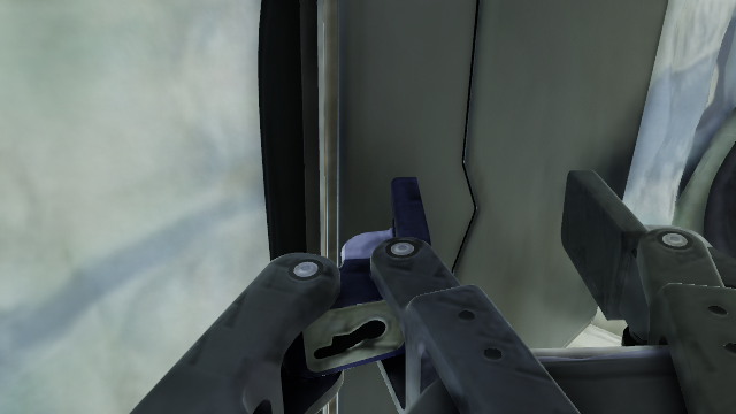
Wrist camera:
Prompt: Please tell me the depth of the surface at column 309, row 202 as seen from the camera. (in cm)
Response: ~18.0 cm

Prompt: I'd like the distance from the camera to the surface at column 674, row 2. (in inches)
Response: ~12.5 in

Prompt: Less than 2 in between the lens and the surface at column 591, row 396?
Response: no

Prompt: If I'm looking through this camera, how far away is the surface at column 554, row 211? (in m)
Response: ~0.279 m

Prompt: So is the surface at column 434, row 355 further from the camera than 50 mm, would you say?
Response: yes

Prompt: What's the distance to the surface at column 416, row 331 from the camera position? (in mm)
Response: ~95 mm

